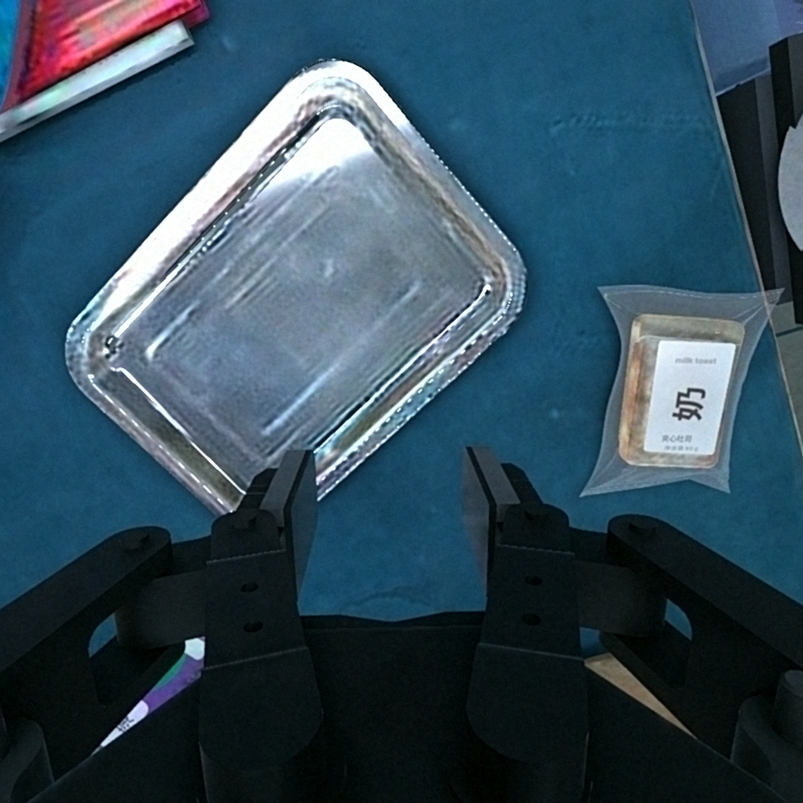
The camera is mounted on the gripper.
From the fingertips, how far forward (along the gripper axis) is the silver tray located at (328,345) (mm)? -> 245 mm
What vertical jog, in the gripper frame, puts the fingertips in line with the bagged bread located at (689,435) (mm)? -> 59 mm down
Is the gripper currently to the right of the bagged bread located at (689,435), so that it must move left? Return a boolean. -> false
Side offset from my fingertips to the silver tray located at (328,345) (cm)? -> 3.8 cm left
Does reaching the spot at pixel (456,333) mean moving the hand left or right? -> right
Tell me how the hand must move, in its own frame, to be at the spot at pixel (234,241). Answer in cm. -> 9.5 cm left, then 5.6 cm up, then 24.8 cm forward
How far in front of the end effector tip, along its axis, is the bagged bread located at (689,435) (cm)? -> 20.2 cm
